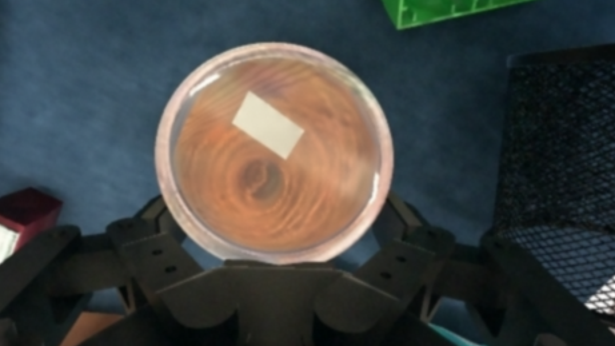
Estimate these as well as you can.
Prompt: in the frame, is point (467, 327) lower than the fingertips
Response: yes

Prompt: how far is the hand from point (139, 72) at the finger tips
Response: 10.1 cm

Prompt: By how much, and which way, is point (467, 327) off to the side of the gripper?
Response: right 12.6 cm

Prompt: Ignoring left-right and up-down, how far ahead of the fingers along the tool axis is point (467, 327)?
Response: 3.1 cm

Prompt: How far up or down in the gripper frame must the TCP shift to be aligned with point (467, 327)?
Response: down 10.7 cm

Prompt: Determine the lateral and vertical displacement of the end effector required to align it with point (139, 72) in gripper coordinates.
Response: left 7.5 cm, up 5.9 cm

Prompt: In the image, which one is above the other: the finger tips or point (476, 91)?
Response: point (476, 91)

